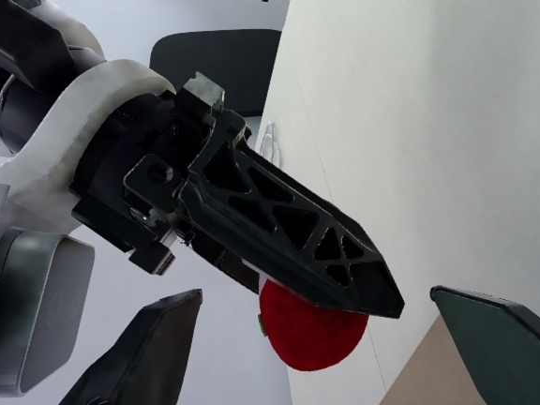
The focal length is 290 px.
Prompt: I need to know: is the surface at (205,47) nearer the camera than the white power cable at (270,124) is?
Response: No.

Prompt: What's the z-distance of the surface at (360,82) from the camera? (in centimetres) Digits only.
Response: 31.9

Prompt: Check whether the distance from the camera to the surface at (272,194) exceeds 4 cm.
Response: Yes.

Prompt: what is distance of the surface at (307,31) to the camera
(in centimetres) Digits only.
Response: 46.4

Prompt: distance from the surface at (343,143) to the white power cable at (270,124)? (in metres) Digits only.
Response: 0.338

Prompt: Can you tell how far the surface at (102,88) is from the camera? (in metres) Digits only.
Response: 0.082

